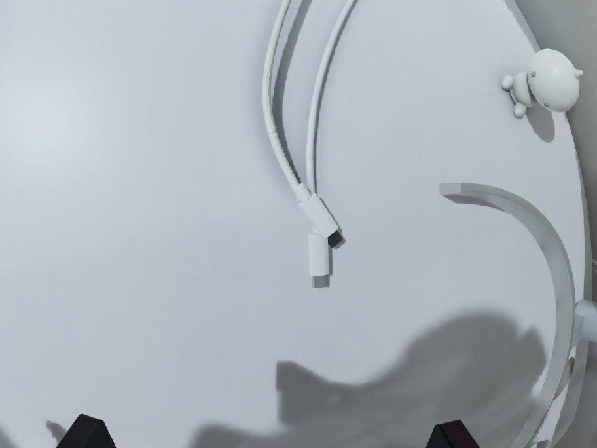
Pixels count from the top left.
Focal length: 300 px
The camera sees the white figurine at <544, 85> at a depth of 15.2 cm.
Measured from the camera, the white charging cable at <319, 81> is 15.2 cm away.
Pixel <246, 445> sits 16.0 cm from the camera.
